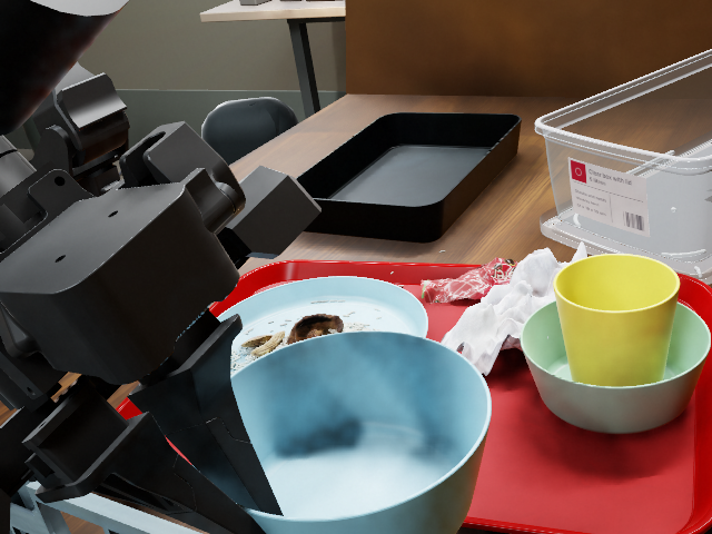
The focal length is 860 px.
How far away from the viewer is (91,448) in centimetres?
25.7

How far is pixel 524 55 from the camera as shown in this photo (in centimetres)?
118.4

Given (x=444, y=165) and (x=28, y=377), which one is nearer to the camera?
(x=28, y=377)

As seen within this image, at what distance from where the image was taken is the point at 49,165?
26.6 centimetres

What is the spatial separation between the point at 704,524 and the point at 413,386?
18.9 cm

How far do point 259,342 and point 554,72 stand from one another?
0.679 m

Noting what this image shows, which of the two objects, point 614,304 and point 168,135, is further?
point 614,304

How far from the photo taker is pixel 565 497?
0.502m

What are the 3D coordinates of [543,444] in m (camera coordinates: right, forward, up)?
(0.120, 0.547, -0.113)

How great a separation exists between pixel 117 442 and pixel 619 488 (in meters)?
0.343

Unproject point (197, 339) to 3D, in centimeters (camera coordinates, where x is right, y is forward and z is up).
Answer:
(-5.4, 29.2, -2.5)

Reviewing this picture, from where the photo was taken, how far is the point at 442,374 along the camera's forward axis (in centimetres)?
37.1

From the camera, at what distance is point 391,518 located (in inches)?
11.39

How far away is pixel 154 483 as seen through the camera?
10.68 inches

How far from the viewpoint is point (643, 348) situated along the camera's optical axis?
0.525 meters

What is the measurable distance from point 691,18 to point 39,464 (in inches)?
39.91

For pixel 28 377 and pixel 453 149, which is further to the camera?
pixel 453 149
